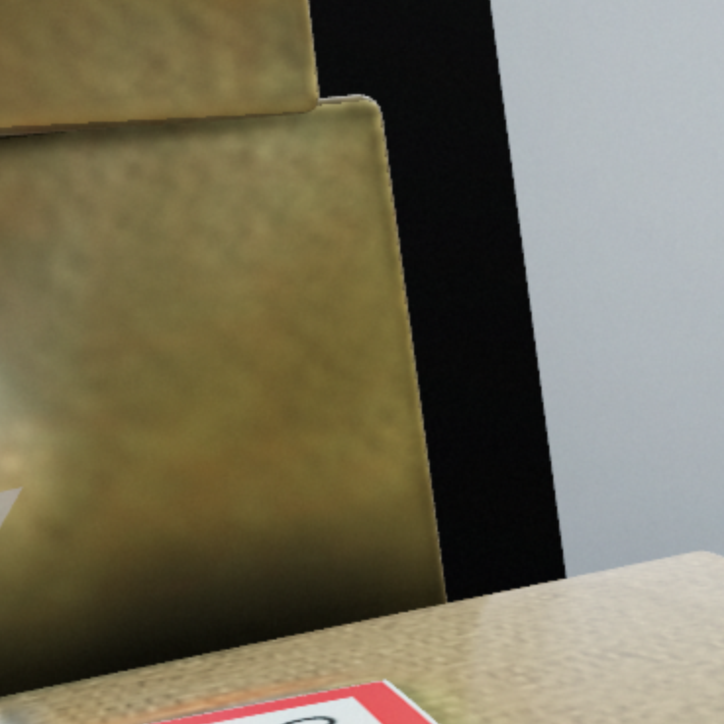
How far back from the lens is the point at 142,197, in millimetres?
=> 168mm
What depth would a depth sensor at the camera report for the point at 263,462, in millimetres?
=> 176mm
How much farther into the scene does the point at 328,483 lie than the point at 97,707, in millimetres?
=> 30mm
What distance separates the point at 104,236 from the camera, in millimetres?
=> 168mm
